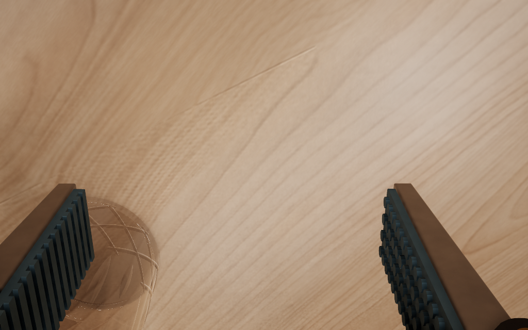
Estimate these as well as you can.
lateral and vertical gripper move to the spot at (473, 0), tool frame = 9.8 centimeters right; 4.6 centimeters up
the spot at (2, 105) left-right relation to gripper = Left
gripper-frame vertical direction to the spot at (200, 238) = Down
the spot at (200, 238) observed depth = 29.0 centimeters
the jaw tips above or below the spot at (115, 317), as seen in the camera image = Above
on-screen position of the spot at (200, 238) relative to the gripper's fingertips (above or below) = Below
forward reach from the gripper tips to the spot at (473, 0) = 10.1 centimeters
